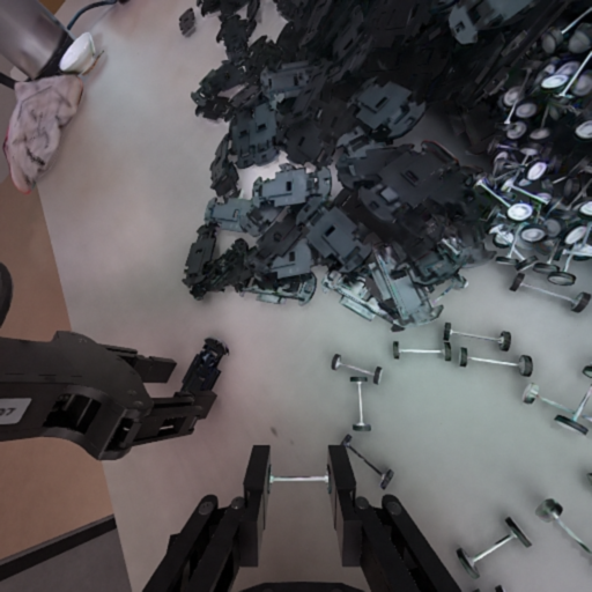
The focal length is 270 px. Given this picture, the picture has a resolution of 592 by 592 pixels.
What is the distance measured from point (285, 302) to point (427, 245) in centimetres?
9.9

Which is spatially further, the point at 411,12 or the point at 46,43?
the point at 46,43

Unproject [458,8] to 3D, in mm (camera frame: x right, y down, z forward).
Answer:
(93, -164, 152)

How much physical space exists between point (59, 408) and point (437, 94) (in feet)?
0.893

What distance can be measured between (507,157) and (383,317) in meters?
0.122

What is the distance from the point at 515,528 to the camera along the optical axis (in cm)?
11.2

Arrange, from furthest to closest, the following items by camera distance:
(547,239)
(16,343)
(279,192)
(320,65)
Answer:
(320,65)
(279,192)
(547,239)
(16,343)

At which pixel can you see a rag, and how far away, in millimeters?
[46, 131], 509 millimeters

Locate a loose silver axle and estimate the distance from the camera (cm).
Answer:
(448,345), 14.2 cm

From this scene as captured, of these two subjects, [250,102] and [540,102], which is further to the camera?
[250,102]

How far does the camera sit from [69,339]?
0.507ft

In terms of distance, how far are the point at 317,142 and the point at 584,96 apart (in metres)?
0.154

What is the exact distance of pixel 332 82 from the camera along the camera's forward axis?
0.719 feet

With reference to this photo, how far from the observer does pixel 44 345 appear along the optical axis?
0.135 metres

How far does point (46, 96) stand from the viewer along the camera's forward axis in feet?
1.796

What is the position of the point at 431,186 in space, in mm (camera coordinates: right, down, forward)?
(77, -62, 152)

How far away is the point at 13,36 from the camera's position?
0.555 meters

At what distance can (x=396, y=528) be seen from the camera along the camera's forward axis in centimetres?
8.2

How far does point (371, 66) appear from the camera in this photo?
0.192m
